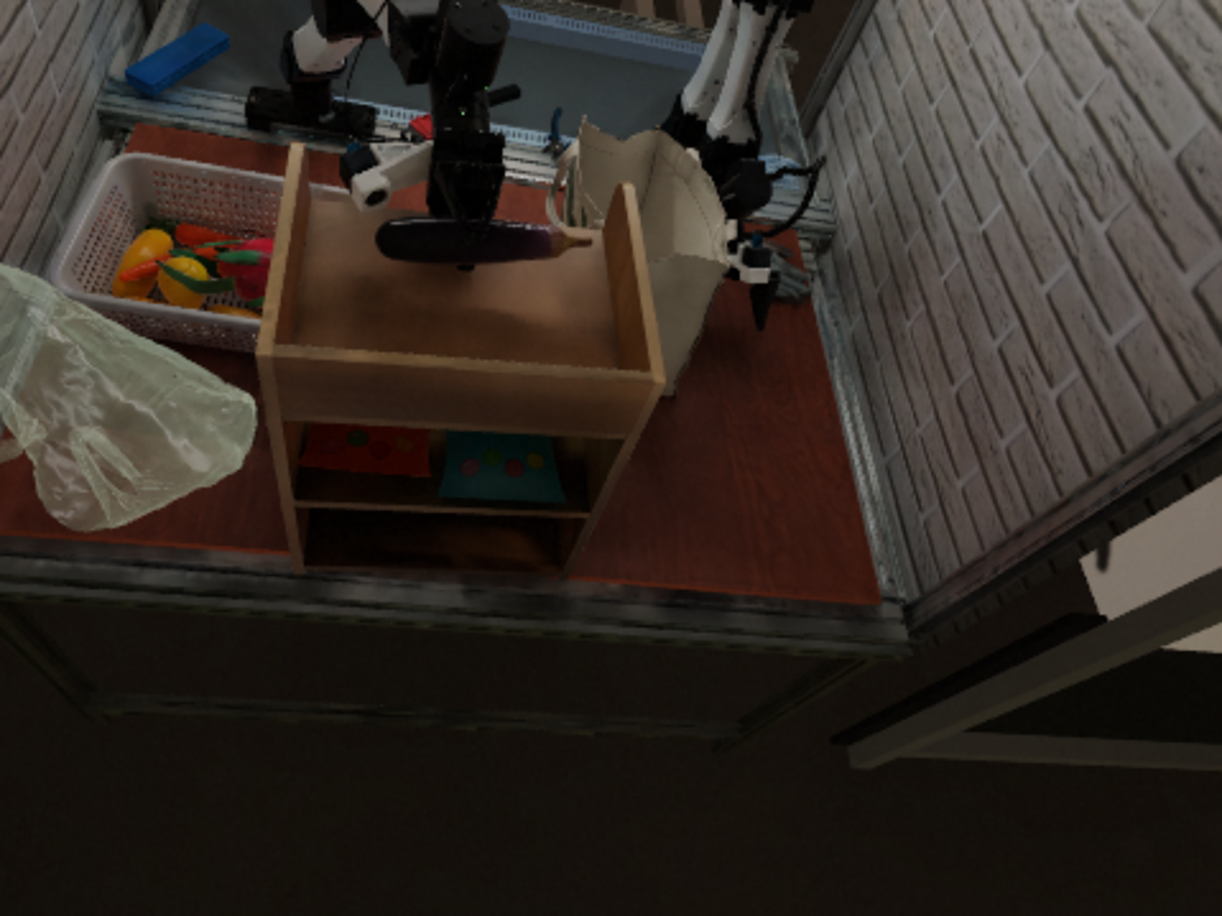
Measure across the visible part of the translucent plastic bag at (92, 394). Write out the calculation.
True size ≈ 22.3 cm
Edge pixels: (43, 500), (124, 327)
Apparent size = √((124 - 43)² + (500 - 327)²) = 191 px
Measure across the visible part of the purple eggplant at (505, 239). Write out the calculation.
True size ≈ 20.1 cm
Edge pixels: (375, 239), (591, 239)
Apparent size = 591 - 375 = 216 px
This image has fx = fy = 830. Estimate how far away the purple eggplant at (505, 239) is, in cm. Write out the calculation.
Depth = focal length · true size / apparent size = 830 · 20.1 / 216 = 77.2 cm
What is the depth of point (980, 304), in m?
1.069
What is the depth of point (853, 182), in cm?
144.9
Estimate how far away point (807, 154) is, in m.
1.600
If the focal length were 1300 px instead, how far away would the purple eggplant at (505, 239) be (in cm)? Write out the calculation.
Depth = focal length · true size / apparent size = 1300 · 20.1 / 216 = 121.0 cm
